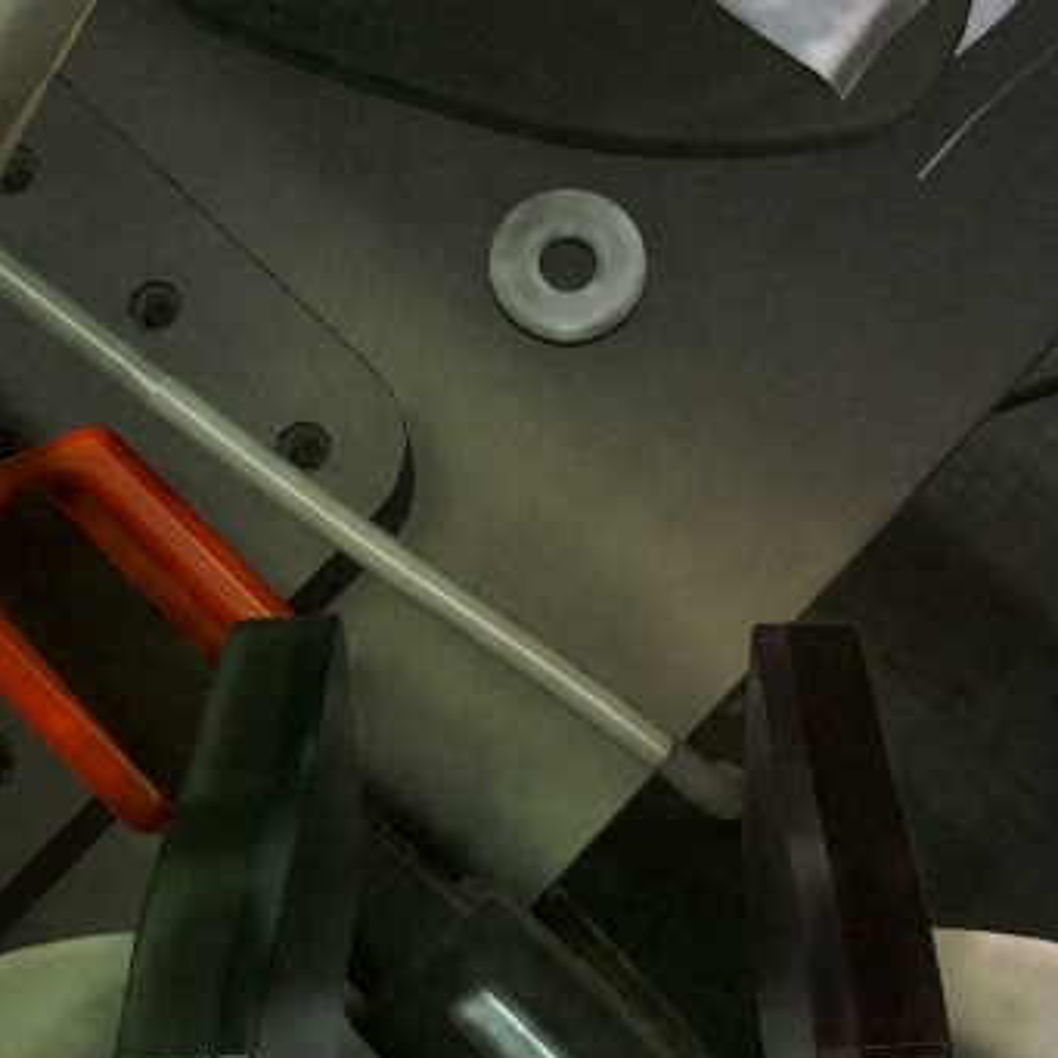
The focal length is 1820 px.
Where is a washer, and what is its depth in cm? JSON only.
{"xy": [606, 290], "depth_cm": 22.9}
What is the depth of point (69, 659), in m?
0.193
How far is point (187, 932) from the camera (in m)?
0.095
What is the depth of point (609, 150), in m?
0.233
